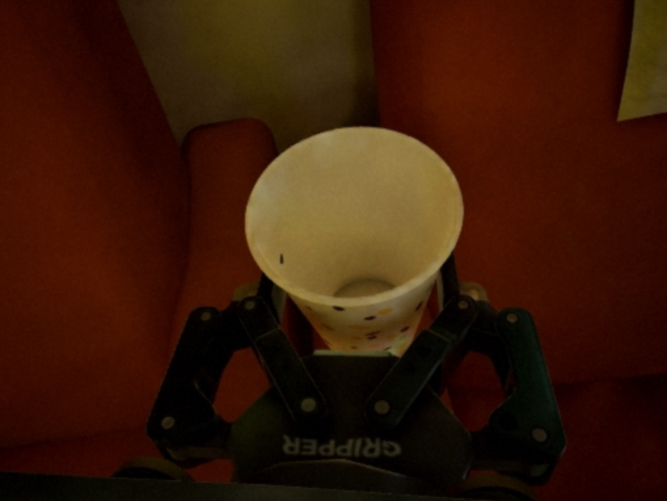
Q: Depth ordering question: the white paper cup @ (354,257) in front of pixel (498,425) relative to the camera? (yes/no)
A: no
Q: Quick one: depth of pixel (498,49)? Give it in cm.
A: 21.6 centimetres
Q: Would pixel (20,154) be farther from the viewpoint than pixel (143,192)? (yes/no)
A: no
Q: Camera-to-pixel (125,341) range? Give it in cm.
A: 33.2 centimetres
